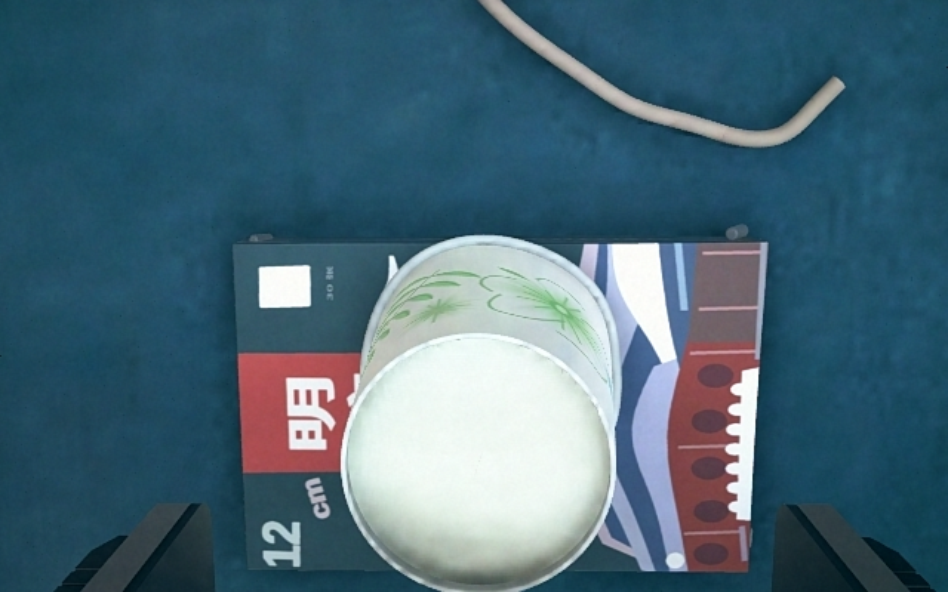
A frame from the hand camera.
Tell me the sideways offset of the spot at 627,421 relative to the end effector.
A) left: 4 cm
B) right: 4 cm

B

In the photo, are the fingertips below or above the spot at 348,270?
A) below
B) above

A

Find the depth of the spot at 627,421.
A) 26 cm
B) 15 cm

A

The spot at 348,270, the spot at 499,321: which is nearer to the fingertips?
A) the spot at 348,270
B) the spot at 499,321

B

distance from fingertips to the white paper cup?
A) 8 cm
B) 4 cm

B

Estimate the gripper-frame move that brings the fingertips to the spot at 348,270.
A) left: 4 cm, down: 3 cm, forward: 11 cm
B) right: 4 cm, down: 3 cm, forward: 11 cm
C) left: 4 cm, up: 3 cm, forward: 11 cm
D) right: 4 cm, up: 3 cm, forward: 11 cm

C

